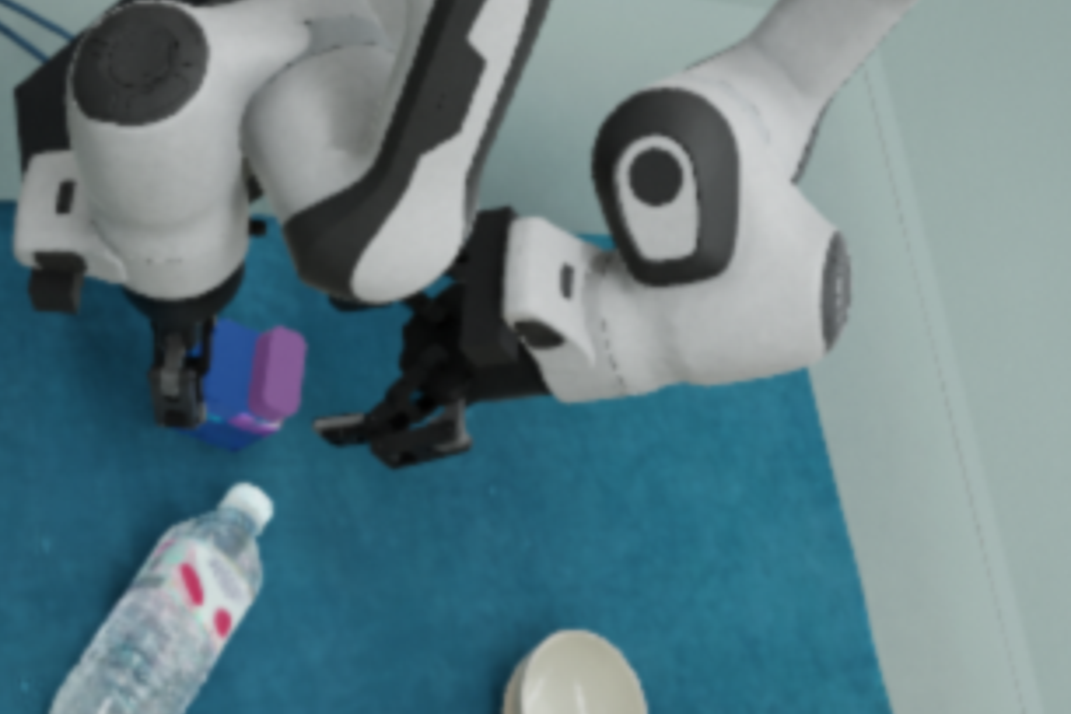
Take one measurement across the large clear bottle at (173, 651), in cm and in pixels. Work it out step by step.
Real size ~ 7.1 cm
Opposite edges: (112, 611), (208, 675)
Size in pixels = sqrt((208 - 112)**2 + (675 - 611)**2) = 115 px
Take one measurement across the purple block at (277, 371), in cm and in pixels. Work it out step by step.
Real size ~ 7.0 cm
Opposite edges: (256, 433), (291, 332)
Size in pixels = sqrt((291 - 256)**2 + (433 - 332)**2) = 107 px
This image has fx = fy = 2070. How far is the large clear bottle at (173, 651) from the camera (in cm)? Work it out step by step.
Distance = focal length * real size / size in pixels = 2070 * 7.1 / 115 = 127.8 cm
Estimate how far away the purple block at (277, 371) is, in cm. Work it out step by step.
Distance = focal length * real size / size in pixels = 2070 * 7.0 / 107 = 135.4 cm
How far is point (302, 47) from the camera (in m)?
1.055
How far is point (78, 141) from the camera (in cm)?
104.6
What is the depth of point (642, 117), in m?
1.153
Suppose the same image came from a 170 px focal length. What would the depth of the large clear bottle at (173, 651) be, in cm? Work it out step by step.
Distance = focal length * real size / size in pixels = 170 * 7.1 / 115 = 10.5 cm
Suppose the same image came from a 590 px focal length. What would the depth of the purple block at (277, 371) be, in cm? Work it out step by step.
Distance = focal length * real size / size in pixels = 590 * 7.0 / 107 = 38.6 cm
